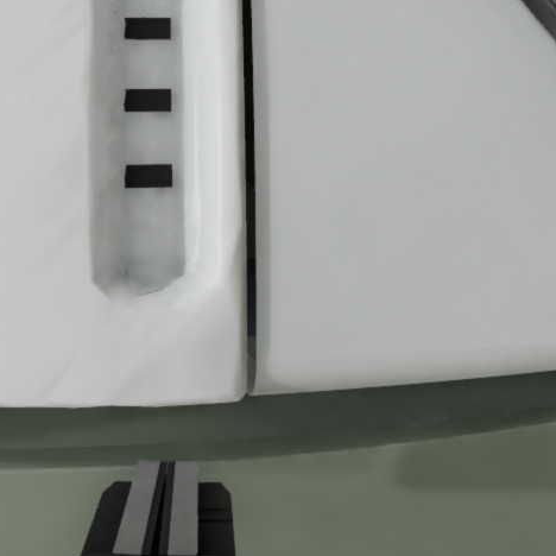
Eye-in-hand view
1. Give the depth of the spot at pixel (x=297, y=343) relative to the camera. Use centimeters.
15.3
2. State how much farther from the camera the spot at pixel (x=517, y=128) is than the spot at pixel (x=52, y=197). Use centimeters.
3.0
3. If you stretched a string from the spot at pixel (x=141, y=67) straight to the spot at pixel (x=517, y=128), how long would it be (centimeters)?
10.8
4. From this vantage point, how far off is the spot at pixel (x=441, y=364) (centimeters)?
16.5
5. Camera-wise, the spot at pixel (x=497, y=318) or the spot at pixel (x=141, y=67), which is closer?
spot at pixel (x=141, y=67)
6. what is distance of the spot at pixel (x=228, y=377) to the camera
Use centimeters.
14.6
